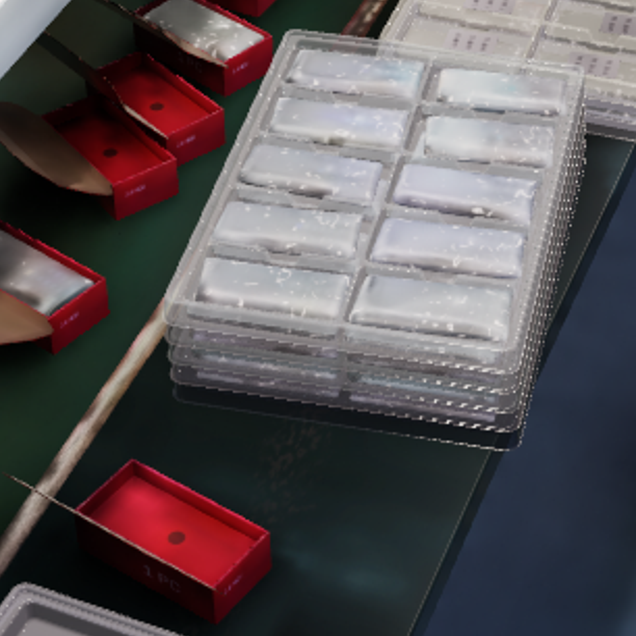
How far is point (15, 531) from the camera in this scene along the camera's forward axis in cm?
159.7

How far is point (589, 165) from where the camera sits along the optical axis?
76.56 inches

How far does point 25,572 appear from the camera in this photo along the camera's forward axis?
1.568 metres

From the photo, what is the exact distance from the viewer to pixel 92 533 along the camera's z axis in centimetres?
155.8

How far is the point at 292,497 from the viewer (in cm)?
162.1

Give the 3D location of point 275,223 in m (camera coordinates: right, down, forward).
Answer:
(-0.037, -0.081, 1.725)

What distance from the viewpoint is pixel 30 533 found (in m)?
1.599

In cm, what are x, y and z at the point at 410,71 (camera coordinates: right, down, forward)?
(8.8, -23.4, 189.4)

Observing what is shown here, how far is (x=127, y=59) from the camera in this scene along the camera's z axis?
2024 millimetres

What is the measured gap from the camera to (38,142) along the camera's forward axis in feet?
6.174

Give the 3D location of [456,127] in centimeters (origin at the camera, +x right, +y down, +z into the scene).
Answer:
(12.6, -17.4, 182.5)

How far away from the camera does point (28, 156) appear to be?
6.021ft
